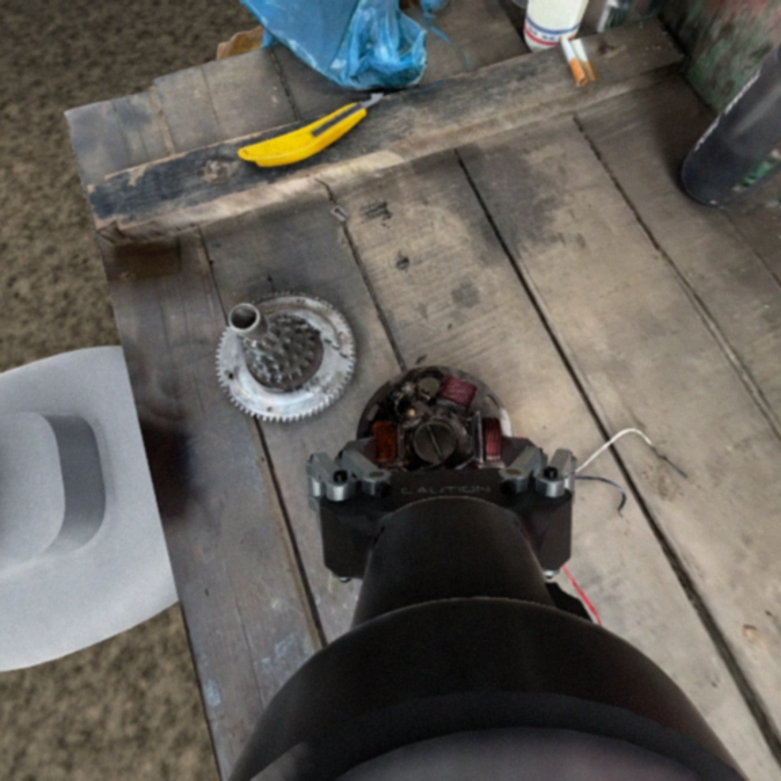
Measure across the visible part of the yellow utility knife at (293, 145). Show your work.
Physical span ≈ 12.8 cm
Edges: (247, 165), (364, 116)
Span in pixels = sqrt((364 - 247)^2 + (165 - 116)^2) = 127 px
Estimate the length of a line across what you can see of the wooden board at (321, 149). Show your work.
Physical span ≈ 63.9 cm
Edges: (93, 218), (676, 43)
Span in pixels = sqrt((676 - 93)^2 + (218 - 43)^2) = 609 px
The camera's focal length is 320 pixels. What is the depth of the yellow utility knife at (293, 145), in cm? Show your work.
Depth = focal length * physical span / span in pixels = 320 * 12.8 / 127 = 32.3 cm
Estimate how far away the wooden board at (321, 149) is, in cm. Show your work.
Depth = focal length * physical span / span in pixels = 320 * 63.9 / 609 = 33.6 cm
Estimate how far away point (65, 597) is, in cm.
53.3
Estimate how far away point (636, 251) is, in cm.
32.4
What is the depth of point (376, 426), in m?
0.22
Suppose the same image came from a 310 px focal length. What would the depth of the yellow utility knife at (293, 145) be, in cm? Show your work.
Depth = focal length * physical span / span in pixels = 310 * 12.8 / 127 = 31.2 cm
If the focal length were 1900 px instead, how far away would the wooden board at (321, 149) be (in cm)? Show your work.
Depth = focal length * physical span / span in pixels = 1900 * 63.9 / 609 = 199.4 cm
